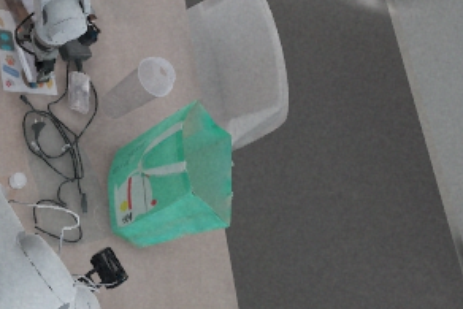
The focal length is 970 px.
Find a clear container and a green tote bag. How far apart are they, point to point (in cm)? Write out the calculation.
Clear container: at (124, 95), depth ≈ 221.6 cm
Green tote bag: at (170, 162), depth ≈ 206.7 cm
Gap across the image ≈ 18.4 cm
Depth gap = 221.6 - 206.7 = 14.9 cm
Distance = sqrt(gap across the image^2 + depth gap^2) = sqrt(18.4^2 + 14.9^2) = 23.7 cm
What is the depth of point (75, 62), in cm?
227.5
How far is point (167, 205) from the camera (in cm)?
206.5
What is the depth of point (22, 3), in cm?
223.0
